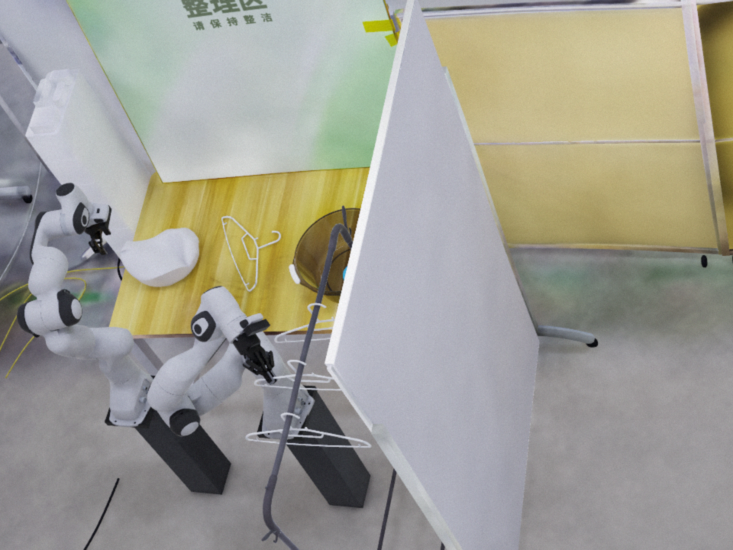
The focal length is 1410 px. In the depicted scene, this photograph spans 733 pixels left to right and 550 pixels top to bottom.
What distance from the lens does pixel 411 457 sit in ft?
13.061

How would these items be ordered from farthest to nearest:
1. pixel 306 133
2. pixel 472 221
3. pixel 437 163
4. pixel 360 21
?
pixel 306 133
pixel 360 21
pixel 472 221
pixel 437 163

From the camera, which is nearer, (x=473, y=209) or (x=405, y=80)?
(x=405, y=80)

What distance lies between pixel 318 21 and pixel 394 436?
5.741ft

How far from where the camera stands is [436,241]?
13.852 feet

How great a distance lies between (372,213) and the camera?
3.696m

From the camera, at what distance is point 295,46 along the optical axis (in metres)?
5.067

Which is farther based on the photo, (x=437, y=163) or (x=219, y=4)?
(x=219, y=4)

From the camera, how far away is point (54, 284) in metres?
4.589

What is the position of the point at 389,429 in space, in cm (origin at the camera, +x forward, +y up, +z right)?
(380.9, -41.7, 6.1)

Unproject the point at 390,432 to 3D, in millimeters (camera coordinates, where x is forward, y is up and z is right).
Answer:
(3820, -426, 65)

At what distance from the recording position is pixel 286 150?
5.478 m

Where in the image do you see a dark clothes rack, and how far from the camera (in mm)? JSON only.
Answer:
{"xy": [267, 494], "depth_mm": 3935}

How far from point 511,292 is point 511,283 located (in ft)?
0.109

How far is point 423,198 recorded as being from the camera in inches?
161.52

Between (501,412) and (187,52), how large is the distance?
1732 millimetres

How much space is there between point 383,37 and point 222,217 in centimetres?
104.2

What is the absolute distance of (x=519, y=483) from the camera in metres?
5.161
